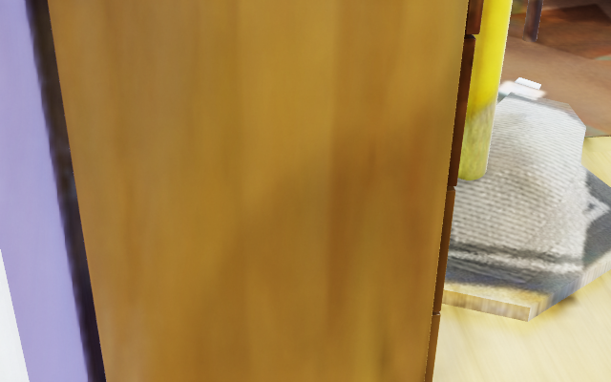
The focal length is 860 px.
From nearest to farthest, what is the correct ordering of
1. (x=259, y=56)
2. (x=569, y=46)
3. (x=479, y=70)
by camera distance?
(x=259, y=56), (x=479, y=70), (x=569, y=46)

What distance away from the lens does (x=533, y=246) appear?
1.540 metres

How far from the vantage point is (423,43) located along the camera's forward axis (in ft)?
2.714

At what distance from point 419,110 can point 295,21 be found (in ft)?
0.528

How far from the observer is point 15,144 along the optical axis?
69.2 centimetres

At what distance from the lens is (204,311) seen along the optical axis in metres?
0.967

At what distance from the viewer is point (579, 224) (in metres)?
1.604

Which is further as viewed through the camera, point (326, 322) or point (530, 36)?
point (530, 36)

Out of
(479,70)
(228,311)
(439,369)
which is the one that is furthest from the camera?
(479,70)

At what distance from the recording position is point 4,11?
2.232ft

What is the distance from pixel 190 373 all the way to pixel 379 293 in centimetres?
24.3

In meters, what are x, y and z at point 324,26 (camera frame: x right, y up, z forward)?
(0.017, 0.154, 0.804)

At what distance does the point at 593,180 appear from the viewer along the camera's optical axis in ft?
5.656

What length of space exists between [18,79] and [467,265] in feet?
3.153

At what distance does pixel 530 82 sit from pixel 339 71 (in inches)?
51.18

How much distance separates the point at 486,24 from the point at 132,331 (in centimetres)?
88.1

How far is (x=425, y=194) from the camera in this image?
92.2cm

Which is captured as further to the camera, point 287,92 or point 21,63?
point 287,92

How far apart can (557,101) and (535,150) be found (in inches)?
13.17

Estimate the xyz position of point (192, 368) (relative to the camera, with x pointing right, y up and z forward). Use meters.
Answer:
(-0.133, -0.208, 1.010)

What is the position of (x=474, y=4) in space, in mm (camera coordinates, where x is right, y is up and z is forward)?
(161, 179, 822)

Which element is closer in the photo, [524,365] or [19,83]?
[19,83]

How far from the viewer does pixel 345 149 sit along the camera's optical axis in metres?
0.879
